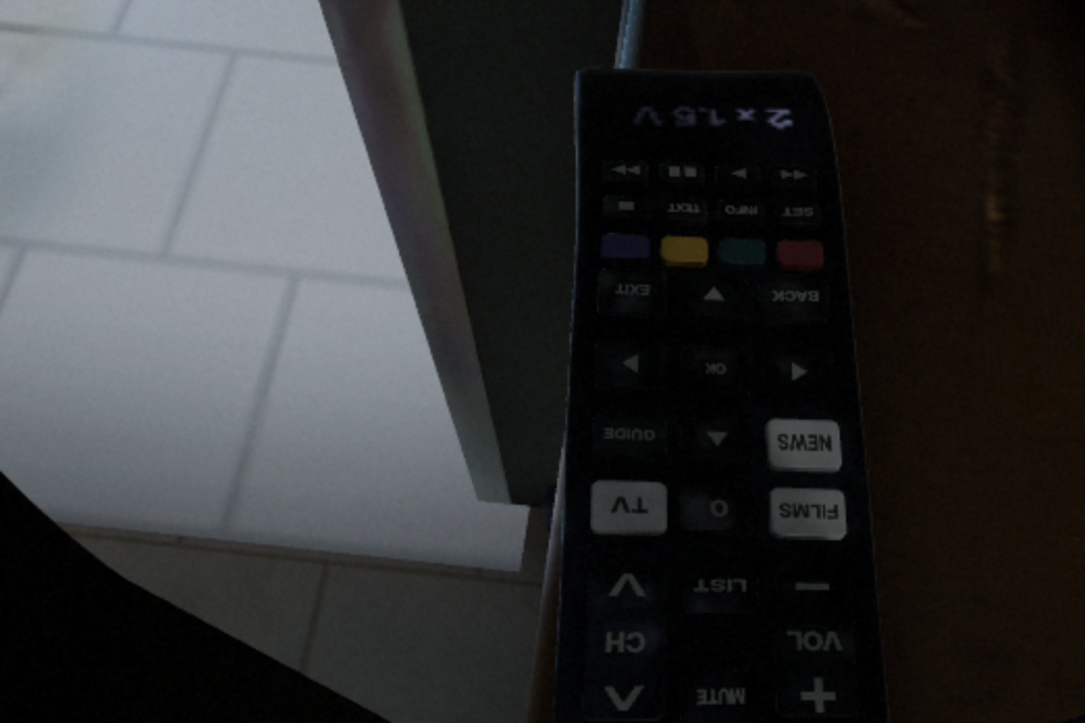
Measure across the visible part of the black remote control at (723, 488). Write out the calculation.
Real size: about 4.2 cm
Edges: (563, 488), (868, 488)
Size in pixels = 868 - 563 = 305 px
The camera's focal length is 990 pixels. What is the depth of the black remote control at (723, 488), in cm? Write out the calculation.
Distance = focal length * real size / size in pixels = 990 * 4.2 / 305 = 13.6 cm
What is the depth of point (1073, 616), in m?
0.16
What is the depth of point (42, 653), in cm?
4.0
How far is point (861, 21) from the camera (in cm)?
21.2
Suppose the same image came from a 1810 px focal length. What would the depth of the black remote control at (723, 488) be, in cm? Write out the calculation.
Distance = focal length * real size / size in pixels = 1810 * 4.2 / 305 = 24.9 cm
